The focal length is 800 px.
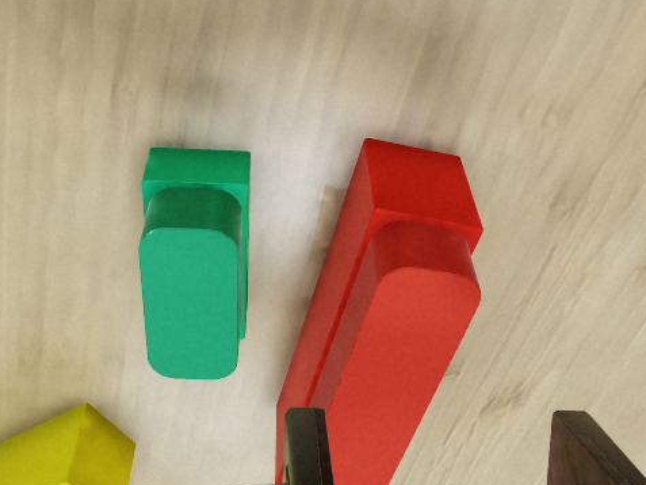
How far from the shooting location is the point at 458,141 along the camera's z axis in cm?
24.9

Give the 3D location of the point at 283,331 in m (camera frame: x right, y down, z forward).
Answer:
(-0.015, 0.033, 0.295)

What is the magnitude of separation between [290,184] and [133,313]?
80 millimetres

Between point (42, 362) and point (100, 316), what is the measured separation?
3.5 centimetres

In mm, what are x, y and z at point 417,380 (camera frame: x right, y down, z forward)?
(26, 39, 228)

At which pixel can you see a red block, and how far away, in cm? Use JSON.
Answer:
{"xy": [367, 323], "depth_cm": 21.4}

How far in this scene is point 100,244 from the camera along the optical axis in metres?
0.268

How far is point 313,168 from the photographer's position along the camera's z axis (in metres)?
0.253

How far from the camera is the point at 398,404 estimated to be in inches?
9.21

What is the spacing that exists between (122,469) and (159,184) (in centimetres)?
14.1

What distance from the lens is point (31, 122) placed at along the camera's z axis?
9.42 inches

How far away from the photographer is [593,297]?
11.42 inches

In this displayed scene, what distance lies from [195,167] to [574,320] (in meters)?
0.151

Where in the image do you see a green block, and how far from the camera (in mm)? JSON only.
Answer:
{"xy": [190, 237], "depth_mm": 218}

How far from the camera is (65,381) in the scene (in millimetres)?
308

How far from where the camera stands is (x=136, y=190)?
0.255m
